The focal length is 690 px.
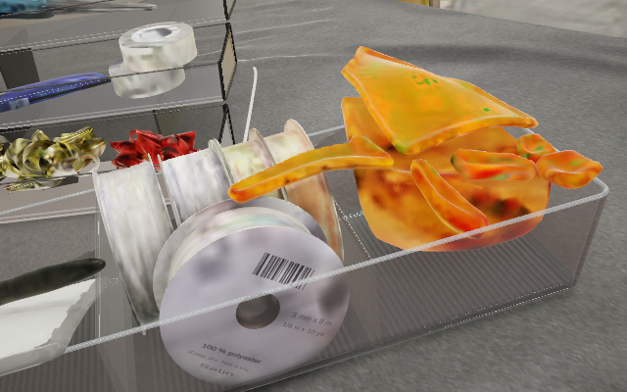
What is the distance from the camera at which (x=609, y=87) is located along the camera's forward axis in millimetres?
514

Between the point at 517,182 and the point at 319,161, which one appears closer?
the point at 319,161

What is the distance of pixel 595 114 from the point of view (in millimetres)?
483

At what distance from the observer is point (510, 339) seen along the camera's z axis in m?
0.31

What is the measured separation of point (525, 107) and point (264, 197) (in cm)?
28.5

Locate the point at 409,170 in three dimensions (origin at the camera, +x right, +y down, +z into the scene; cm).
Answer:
(4.5, -1.2, 32.5)

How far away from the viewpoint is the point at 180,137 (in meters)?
0.47

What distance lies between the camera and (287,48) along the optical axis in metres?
0.69

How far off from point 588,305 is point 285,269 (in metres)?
0.15

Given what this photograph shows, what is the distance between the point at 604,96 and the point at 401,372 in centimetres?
30.3

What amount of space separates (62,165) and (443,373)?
286 millimetres

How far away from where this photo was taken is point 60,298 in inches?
13.03

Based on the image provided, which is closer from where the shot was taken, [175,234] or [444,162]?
[175,234]

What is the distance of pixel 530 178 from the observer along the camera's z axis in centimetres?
31.4

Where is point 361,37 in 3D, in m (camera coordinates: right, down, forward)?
(0.047, -0.157, 0.688)

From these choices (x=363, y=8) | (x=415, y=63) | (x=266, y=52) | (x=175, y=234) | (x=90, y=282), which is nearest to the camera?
(x=175, y=234)

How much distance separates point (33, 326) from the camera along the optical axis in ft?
0.91

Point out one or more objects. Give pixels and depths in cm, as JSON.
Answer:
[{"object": "clear tape roll", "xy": [168, 42], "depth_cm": 49.6}, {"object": "crumpled orange material", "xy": [453, 183], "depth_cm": 31.2}, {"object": "black pen", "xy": [21, 289], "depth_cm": 31.0}, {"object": "gold gift bow", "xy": [83, 146], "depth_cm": 47.8}]
